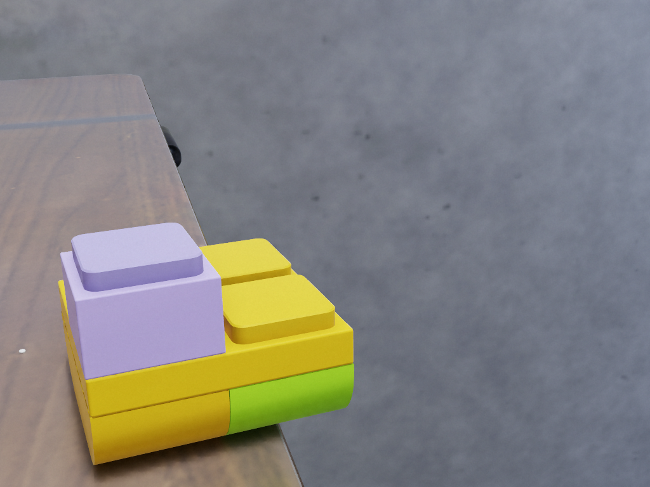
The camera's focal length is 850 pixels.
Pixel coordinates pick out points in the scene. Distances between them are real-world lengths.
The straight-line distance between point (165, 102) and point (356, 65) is 19 cm.
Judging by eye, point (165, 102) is 83 cm from the camera.
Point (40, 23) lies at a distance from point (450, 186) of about 45 cm.
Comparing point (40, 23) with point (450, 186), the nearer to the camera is point (40, 23).
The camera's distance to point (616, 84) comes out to 94 cm.
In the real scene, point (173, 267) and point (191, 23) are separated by 67 cm, point to point.
